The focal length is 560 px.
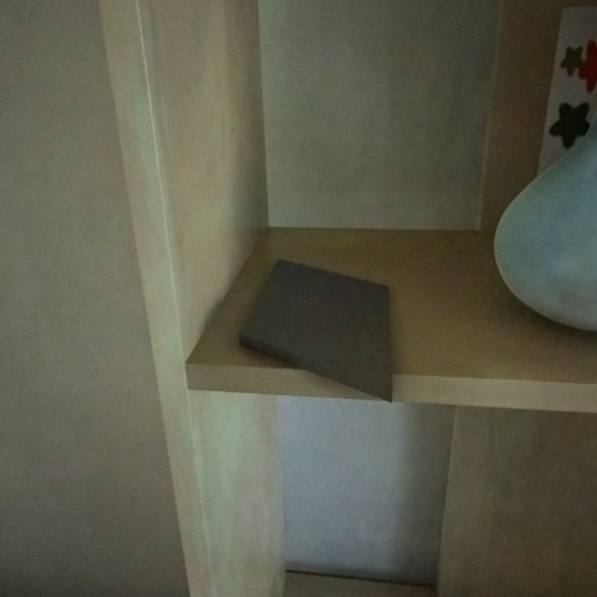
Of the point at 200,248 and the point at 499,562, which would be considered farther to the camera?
the point at 499,562

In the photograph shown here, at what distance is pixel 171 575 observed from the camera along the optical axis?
2.584 ft

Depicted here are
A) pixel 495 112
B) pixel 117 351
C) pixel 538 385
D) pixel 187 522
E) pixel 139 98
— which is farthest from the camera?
pixel 117 351

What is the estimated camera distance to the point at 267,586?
579 millimetres

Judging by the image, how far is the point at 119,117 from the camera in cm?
24.6

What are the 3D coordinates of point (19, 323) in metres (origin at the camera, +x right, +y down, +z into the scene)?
(-0.319, 0.029, 0.637)

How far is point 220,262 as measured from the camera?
1.181ft

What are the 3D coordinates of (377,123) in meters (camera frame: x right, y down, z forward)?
(0.070, -0.155, 0.491)

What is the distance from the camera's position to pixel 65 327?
2.068 feet

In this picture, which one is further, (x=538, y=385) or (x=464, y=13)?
(x=464, y=13)

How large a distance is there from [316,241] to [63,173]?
27.2cm

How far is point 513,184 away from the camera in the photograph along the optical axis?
0.46 metres

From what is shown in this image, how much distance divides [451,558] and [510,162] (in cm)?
45.2

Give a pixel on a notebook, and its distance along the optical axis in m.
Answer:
(314, 316), 0.331 m

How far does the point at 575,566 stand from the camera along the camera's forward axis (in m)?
0.63

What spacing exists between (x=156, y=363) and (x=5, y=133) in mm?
374

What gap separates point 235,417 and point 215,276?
12.2 centimetres

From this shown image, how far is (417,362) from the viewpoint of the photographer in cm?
29.4
